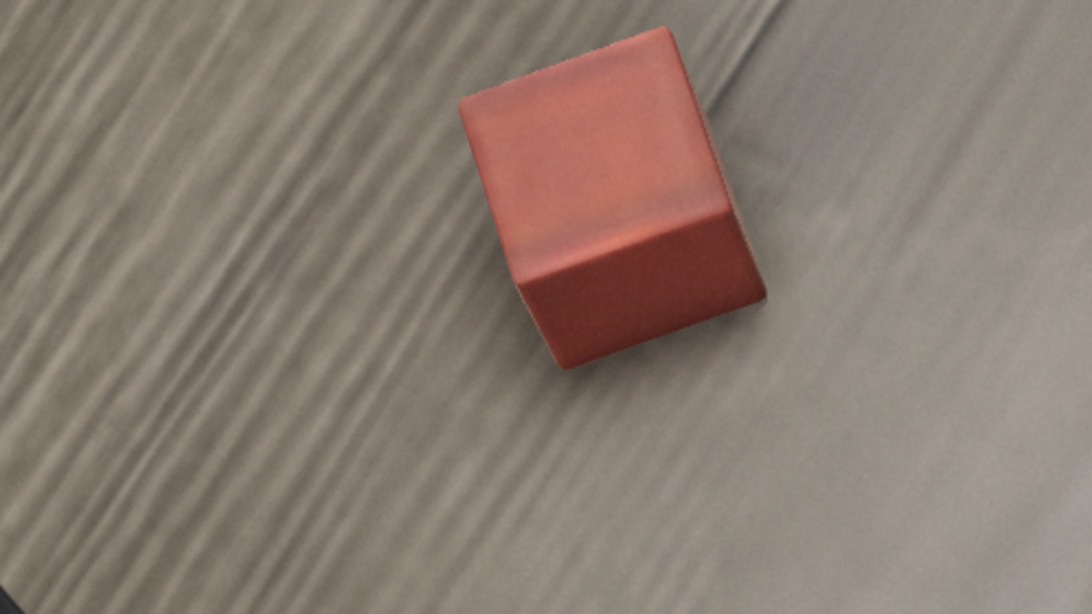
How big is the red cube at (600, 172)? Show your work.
Real size ≈ 4.0 cm
Edges: (561, 62), (659, 337)
Size in the image = √((659 − 561)² + (337 − 62)²) = 292 px
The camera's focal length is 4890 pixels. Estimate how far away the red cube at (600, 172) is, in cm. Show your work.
Distance = focal length × real size ÷ size in the image = 4890 × 4.0 ÷ 292 = 67.0 cm
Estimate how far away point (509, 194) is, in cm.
63.1
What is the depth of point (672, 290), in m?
0.640
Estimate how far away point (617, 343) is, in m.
0.650
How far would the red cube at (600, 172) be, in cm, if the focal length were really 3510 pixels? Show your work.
Distance = focal length × real size ÷ size in the image = 3510 × 4.0 ÷ 292 = 48.1 cm
